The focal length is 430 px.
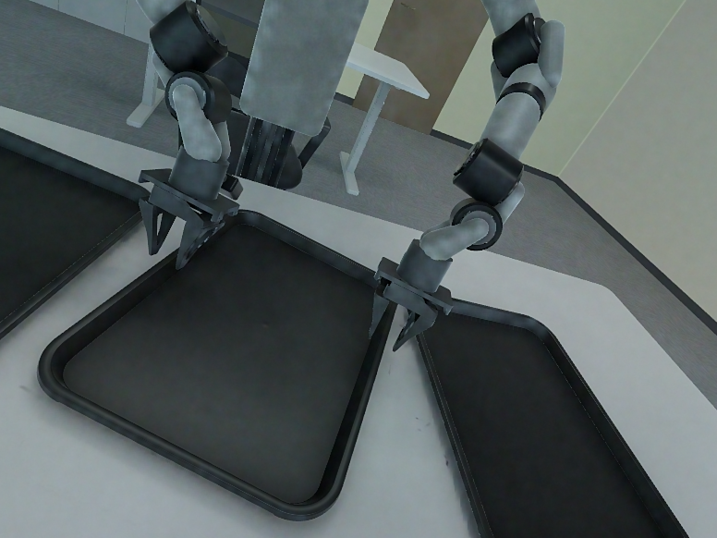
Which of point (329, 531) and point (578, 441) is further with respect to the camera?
point (578, 441)

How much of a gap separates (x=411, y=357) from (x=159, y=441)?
13.82 inches

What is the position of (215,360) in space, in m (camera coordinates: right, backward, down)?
(-0.159, -0.483, 0.102)

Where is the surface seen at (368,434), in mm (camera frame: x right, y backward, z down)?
(11, -494, 186)

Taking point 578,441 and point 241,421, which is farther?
point 578,441

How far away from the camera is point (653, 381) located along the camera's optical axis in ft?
2.784

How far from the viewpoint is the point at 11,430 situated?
0.358m

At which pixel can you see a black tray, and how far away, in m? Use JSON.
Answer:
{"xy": [224, 372], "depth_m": 0.476}

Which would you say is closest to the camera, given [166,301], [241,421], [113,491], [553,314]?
[113,491]

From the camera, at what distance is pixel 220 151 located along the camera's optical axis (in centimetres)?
48.7

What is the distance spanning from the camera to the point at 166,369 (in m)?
0.452

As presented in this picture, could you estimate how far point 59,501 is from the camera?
33.5cm

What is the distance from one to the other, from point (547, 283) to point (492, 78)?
0.524 metres

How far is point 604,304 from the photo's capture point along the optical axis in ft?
3.432

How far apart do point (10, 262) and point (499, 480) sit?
1.987 feet

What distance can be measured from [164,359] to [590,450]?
57.6cm

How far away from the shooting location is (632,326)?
3.311 feet

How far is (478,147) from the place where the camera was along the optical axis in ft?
1.597
